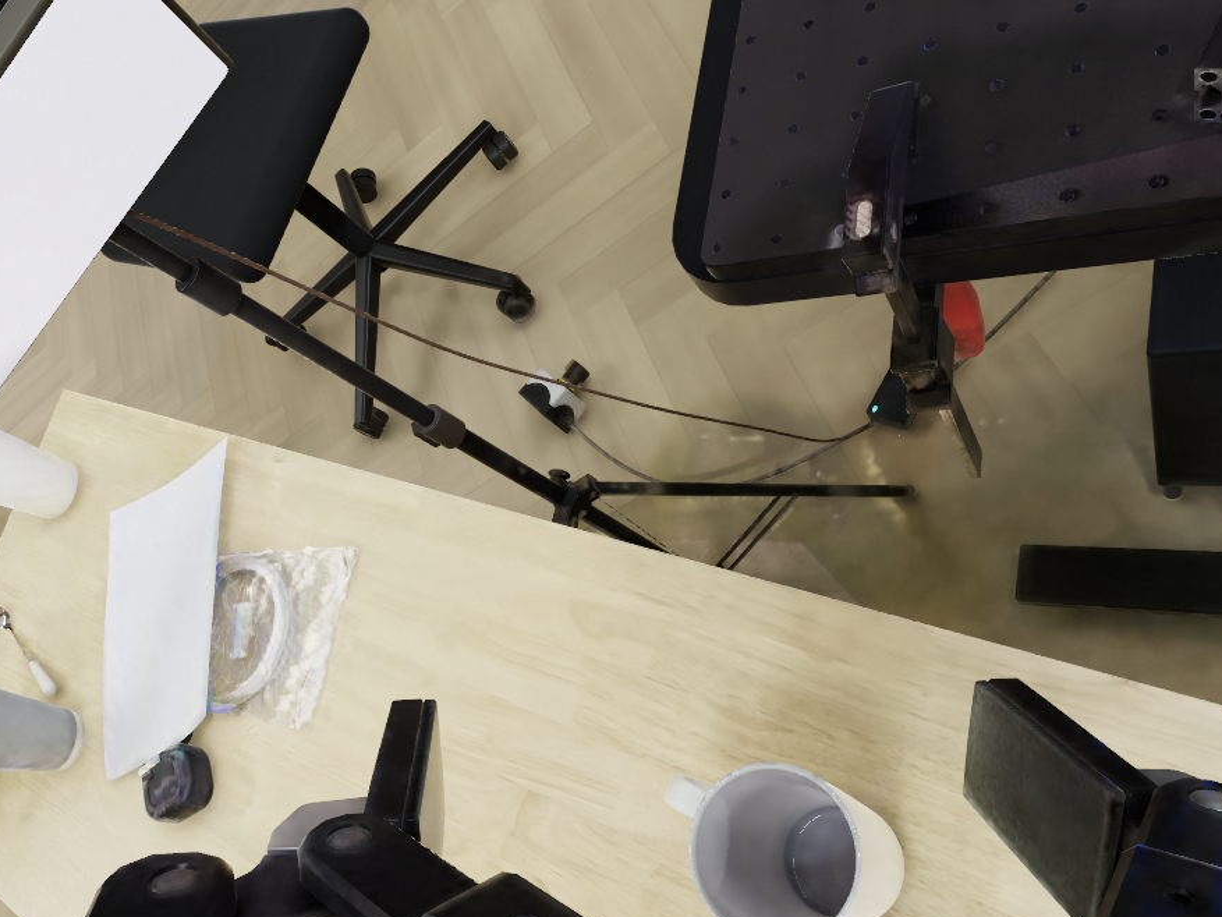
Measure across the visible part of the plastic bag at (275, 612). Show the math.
Actual size: about 15.0 cm
Edges: (254, 716), (288, 550)
Size in the image = sqrt((288 - 254)^2 + (716 - 550)^2) = 169 px
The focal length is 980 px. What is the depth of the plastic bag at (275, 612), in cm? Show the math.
Depth = focal length * actual size / size in the image = 980 * 15.0 / 169 = 87.0 cm
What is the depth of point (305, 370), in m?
2.040
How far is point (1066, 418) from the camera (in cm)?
121.4
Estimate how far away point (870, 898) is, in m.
0.468
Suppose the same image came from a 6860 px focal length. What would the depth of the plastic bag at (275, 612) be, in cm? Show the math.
Depth = focal length * actual size / size in the image = 6860 * 15.0 / 169 = 608.9 cm
